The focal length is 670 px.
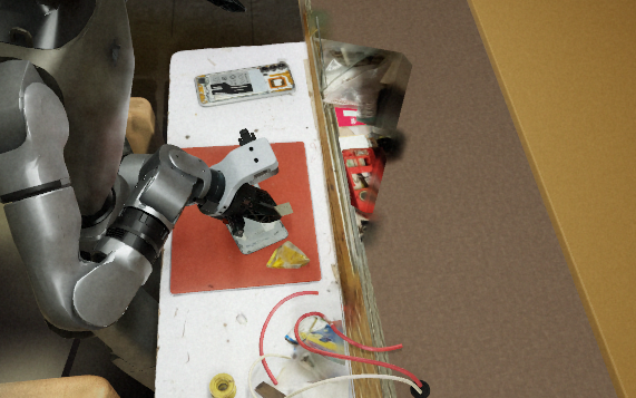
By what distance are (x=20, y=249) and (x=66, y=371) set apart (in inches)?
24.68

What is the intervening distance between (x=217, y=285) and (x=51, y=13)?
1.312 ft

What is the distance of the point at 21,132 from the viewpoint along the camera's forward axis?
0.63 meters

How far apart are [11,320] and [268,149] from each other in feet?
2.33

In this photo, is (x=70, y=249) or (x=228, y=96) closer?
(x=70, y=249)

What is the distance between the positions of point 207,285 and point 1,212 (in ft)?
2.33

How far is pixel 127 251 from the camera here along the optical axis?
0.69 meters

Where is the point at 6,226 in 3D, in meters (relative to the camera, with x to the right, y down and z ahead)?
(-0.634, 0.057, 1.378)

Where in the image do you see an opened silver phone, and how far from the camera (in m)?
(219, 91), 1.137 m

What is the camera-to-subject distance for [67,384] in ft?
2.96

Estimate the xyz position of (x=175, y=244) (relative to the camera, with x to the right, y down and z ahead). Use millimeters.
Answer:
(-201, 64, 952)

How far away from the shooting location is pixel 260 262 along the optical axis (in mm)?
933

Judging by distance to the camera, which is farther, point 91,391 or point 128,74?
point 91,391

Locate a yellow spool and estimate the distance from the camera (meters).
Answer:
[222,382], 0.817 meters

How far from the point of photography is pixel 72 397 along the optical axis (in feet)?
2.92

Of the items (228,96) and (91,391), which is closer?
(91,391)

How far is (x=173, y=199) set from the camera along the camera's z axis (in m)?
0.74

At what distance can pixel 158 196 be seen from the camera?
73.1 cm

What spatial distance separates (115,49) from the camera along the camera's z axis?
0.76m

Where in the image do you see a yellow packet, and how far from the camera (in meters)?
[287,253], 0.934 meters
